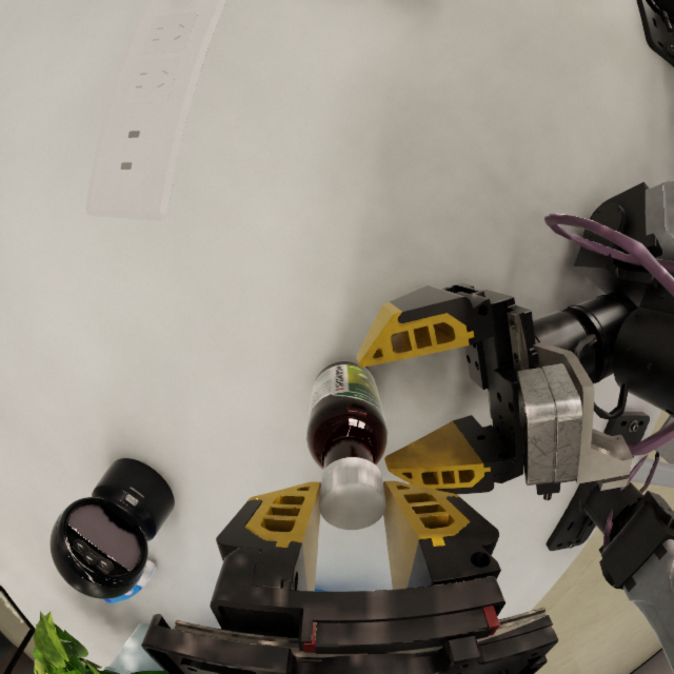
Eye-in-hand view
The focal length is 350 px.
| 3D distance between the white power strip at (138, 164) and the dark brown medicine bottle at (335, 432) | 245 mm |
| farther object (the white power strip at (138, 164) | the spot at (605, 364)) | The white power strip at (138, 164) |
| further back: the spot at (333, 241) or the dark brown medicine bottle at (335, 432) | The spot at (333, 241) |
